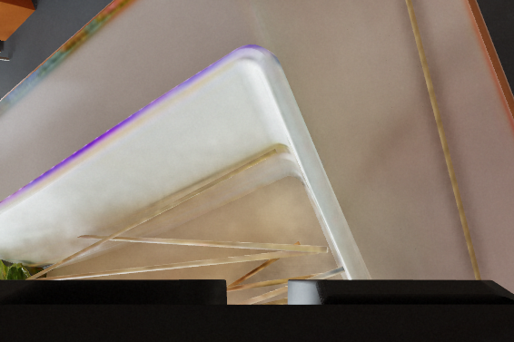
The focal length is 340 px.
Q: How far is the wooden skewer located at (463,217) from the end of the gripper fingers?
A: 115mm.
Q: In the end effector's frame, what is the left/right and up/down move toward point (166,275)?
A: Left: 76mm, down: 40mm.
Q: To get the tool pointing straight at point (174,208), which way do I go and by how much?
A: Left: 63mm, up: 10mm.
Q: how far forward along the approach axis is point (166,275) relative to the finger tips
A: 127mm.
